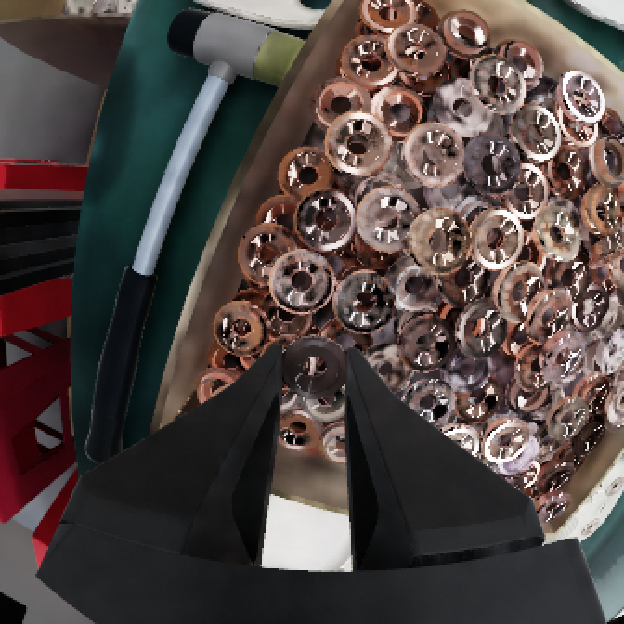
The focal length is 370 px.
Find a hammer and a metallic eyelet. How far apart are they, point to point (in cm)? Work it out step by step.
Hammer: pixel (195, 38), depth ≈ 13.6 cm
Metallic eyelet: pixel (457, 236), depth ≈ 11.1 cm
Difference across the image ≈ 13.8 cm
Depth difference = 13.6 - 11.1 = 2.5 cm
Distance = √(difference across the image² + depth difference²) = √(13.8² + 2.5²) = 14.0 cm
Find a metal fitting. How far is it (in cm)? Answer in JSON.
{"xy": [593, 110], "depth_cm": 9.9}
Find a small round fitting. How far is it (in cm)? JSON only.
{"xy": [298, 350], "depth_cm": 10.7}
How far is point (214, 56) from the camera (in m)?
0.14
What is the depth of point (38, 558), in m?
0.60
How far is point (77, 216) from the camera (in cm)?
37.6
